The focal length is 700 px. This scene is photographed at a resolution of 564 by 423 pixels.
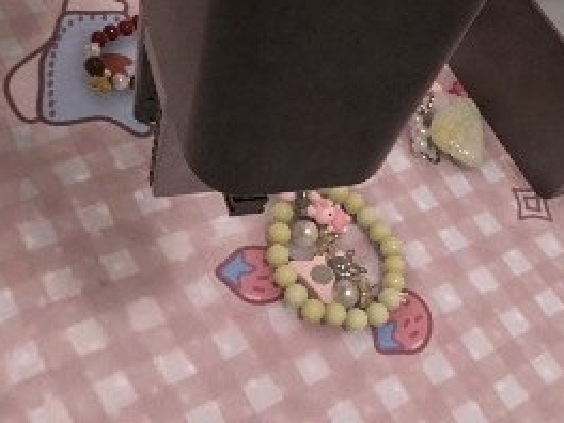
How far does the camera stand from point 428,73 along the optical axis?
0.116 metres

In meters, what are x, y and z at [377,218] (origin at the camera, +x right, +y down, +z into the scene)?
(0.044, 0.004, 0.322)

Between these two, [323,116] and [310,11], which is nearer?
[310,11]

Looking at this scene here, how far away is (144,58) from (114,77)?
123mm

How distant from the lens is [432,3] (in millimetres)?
101

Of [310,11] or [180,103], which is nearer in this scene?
[310,11]

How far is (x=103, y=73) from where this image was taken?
13.10 inches

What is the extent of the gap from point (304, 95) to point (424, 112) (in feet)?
0.894

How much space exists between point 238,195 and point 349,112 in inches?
1.09

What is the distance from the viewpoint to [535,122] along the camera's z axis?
354 millimetres

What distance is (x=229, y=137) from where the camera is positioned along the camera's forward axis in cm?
11.9

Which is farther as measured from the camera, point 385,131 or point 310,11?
point 385,131

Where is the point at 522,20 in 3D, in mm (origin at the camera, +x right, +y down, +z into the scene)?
(118, -94, 347)

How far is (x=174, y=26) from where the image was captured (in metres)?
0.127

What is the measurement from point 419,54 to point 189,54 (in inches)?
1.50

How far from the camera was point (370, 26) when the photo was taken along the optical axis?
0.334 feet

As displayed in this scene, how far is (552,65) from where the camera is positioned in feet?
1.105
